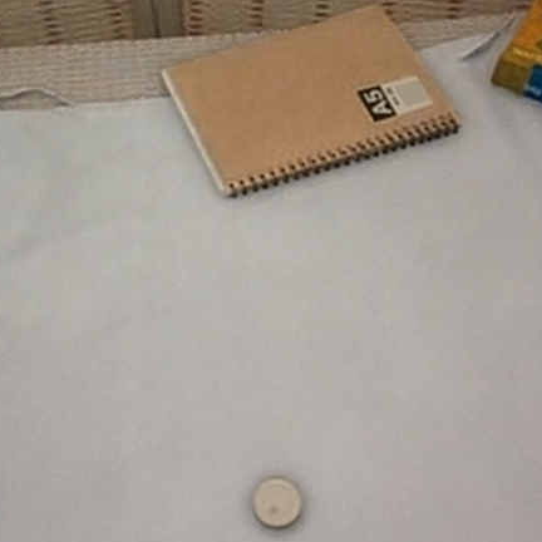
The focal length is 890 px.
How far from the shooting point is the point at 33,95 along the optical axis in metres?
0.75

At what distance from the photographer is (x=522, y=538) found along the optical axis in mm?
550

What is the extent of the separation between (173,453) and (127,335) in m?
0.09

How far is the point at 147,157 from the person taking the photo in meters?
0.71

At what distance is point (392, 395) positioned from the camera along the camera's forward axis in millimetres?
599

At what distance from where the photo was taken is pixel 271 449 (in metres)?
0.58

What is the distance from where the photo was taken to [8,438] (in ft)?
1.90

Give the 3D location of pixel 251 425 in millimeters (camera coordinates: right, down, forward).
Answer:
(-13, 99, 586)

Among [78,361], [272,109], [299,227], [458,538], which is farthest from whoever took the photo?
[272,109]

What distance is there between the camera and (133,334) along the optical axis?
2.035 ft

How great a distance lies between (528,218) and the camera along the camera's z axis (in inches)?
26.81

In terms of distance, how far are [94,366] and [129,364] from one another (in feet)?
0.08

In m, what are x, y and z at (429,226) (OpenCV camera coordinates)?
(0.120, -0.034, 0.675)

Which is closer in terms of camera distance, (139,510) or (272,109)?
(139,510)

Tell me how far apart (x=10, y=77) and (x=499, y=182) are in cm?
42.0

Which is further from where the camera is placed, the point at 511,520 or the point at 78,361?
the point at 78,361

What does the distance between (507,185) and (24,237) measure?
37.3cm
